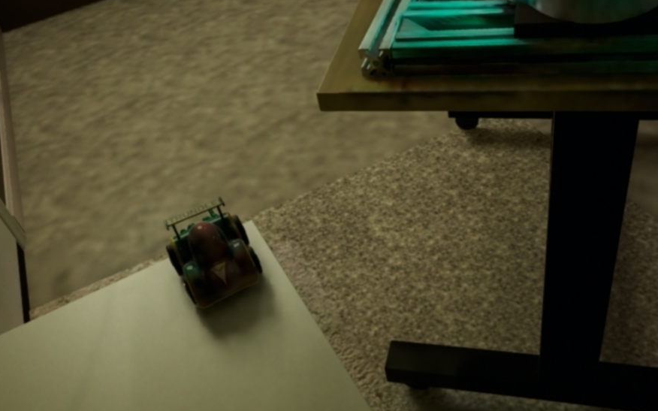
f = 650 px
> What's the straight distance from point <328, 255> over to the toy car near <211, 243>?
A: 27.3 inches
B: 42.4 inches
B
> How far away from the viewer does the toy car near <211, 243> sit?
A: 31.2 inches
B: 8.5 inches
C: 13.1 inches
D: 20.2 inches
D
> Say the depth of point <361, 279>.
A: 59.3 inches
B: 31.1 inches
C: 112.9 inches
A
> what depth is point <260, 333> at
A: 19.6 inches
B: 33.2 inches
A
